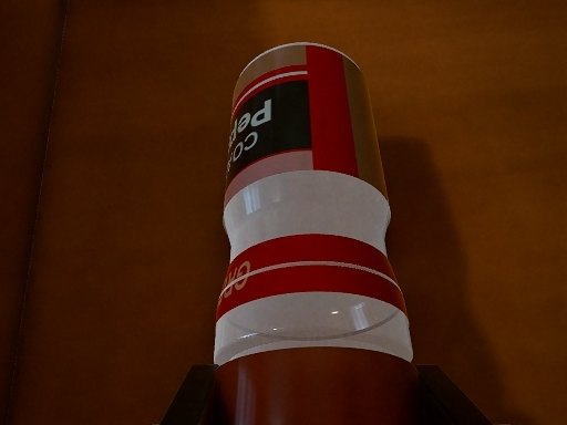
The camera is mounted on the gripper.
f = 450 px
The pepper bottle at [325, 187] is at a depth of 122 mm.
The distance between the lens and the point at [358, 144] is 135 mm.
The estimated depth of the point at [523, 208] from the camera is 186 mm.
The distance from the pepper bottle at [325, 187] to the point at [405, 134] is 98 mm.
